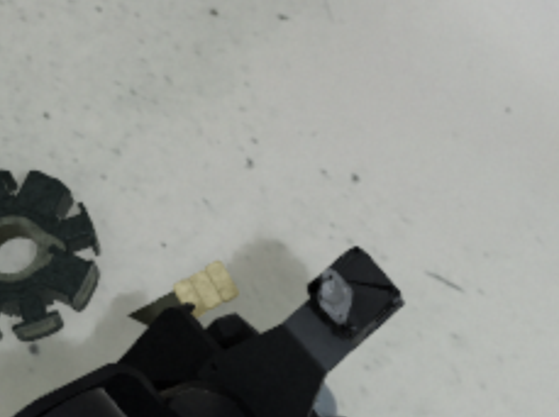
Query: Would the spot at column 76, row 267 be farther from the viewpoint than the spot at column 225, row 332? Return JSON.
Result: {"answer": true}
Query: Camera distance of the spot at column 118, row 384? Measure in centimeters. Roughly is fine. Return JSON.
Result: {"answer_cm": 49}
Query: Which is the closer of the two, the spot at column 20, row 193 or the spot at column 240, row 410? Return JSON.
Result: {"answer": "spot at column 240, row 410"}
Query: Find the distance between the spot at column 340, row 288 and the camera. Measure in centimeters. Roughly is fine. Return JSON.
Result: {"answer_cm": 49}
Query: Give me the depth of the spot at column 291, row 398. Measure in centimeters. Roughly is fine. Return JSON.
Result: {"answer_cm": 52}
Query: Using depth, how far is the spot at column 118, row 384 from the spot at column 240, row 410? Measure in centimeters. Roughly is fine. Return JSON.
Result: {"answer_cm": 5}
